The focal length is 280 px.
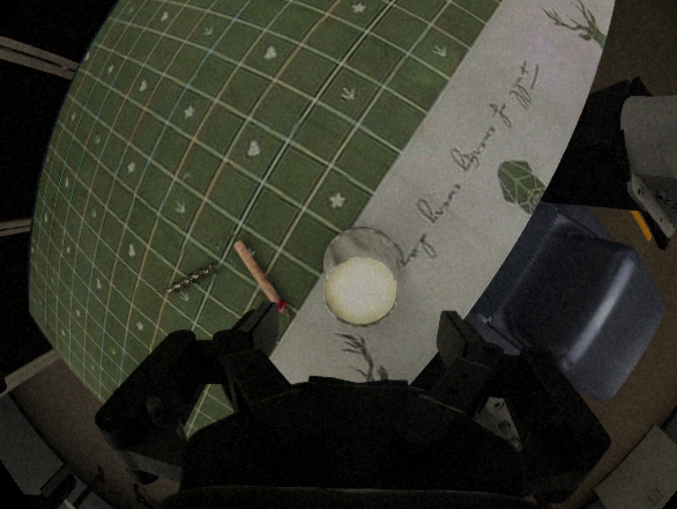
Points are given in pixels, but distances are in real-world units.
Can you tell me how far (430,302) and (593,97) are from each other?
1.427ft

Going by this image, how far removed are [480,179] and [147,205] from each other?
0.371 m

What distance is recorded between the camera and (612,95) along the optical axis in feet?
0.718

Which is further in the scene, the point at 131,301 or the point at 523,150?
the point at 131,301

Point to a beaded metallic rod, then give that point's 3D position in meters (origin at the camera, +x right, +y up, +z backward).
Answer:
[187,280], at (-0.170, -0.030, -0.286)

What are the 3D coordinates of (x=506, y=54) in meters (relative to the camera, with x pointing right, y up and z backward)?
(0.181, 0.216, -0.213)

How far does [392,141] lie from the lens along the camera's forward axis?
247 millimetres

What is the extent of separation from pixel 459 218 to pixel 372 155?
0.338 feet

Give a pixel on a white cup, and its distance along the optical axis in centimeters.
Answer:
(349,280), 19.4 centimeters

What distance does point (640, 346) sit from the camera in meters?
0.236

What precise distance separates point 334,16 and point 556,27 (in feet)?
0.920

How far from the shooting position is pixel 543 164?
0.234 metres

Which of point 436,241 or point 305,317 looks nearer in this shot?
point 436,241

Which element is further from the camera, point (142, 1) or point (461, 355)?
point (142, 1)

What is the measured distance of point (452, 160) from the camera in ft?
0.802

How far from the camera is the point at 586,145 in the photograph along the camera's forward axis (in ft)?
0.845

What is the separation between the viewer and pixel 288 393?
0.204ft

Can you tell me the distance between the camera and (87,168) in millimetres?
281

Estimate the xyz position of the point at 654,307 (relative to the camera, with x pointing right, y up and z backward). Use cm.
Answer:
(46.9, -8.6, -22.2)
